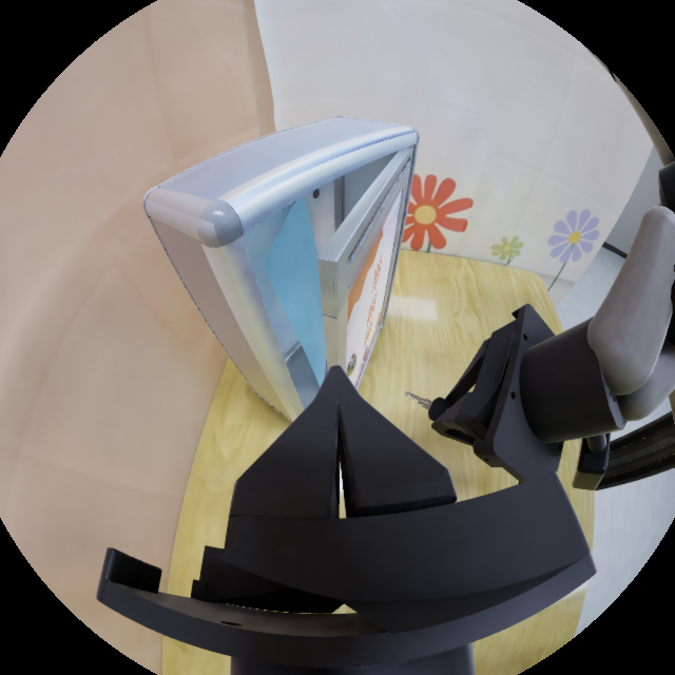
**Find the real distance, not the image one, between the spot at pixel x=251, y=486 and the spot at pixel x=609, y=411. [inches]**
5.0

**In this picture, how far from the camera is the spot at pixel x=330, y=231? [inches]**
11.4

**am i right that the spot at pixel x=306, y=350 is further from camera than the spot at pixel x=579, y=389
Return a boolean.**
true

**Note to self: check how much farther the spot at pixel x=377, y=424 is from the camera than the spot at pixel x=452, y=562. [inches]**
1.3

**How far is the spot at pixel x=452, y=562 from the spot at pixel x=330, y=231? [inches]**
12.1

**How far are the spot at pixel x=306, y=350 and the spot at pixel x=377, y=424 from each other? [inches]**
7.3

